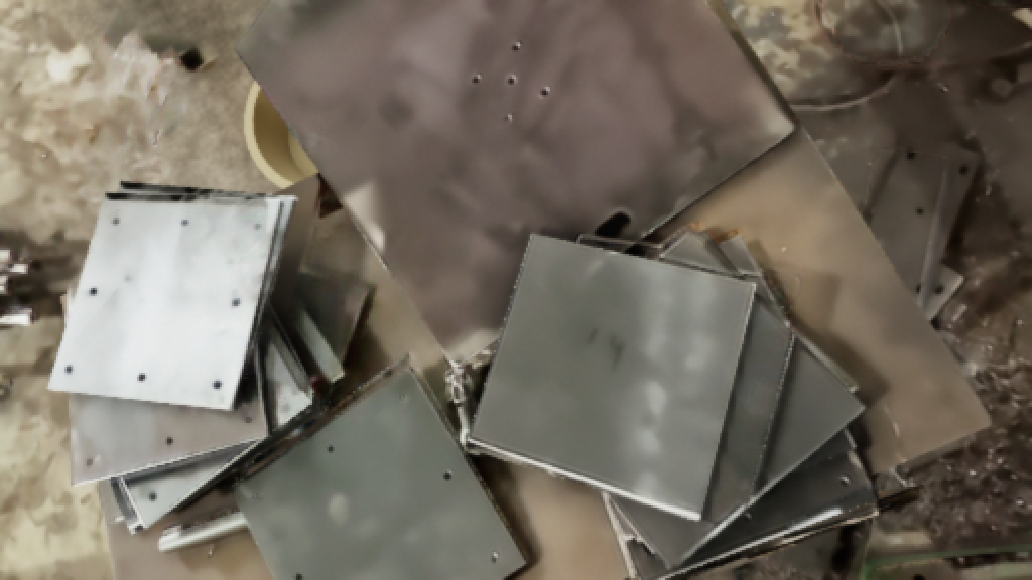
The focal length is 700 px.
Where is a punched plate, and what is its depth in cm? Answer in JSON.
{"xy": [184, 278], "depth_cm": 41.3}
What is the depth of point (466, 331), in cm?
40.5
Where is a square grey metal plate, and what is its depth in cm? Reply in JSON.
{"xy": [563, 383], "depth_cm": 37.1}
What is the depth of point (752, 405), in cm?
35.3
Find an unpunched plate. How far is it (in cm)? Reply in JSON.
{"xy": [807, 395], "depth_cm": 34.9}
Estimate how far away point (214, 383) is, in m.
0.39
